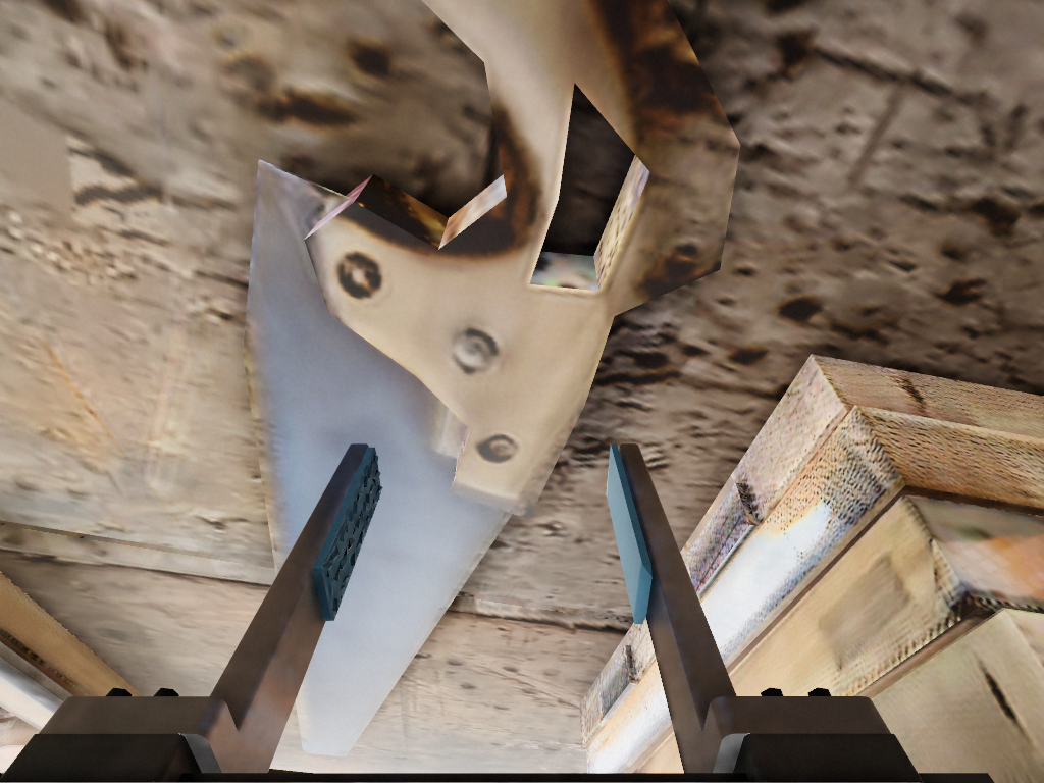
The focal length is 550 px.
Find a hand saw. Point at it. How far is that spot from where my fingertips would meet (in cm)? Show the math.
Where the fingertips would meet: pixel (494, 469), depth ≈ 17.8 cm
Hand saw: pixel (393, 373), depth ≈ 17.2 cm
Forward = object depth − fingertip depth = 17.2 − 17.8 = -0.6 cm
Right of the fingertips ≈ -3.2 cm
Down from the fingertips ≈ -3.1 cm
Total distance = √(forward² + right² + down²) = √((-0.6)² + (-3.2)² + (-3.1)²) = 4.5 cm
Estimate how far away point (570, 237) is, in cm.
15.2
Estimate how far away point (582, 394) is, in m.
0.157
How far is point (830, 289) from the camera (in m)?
0.160
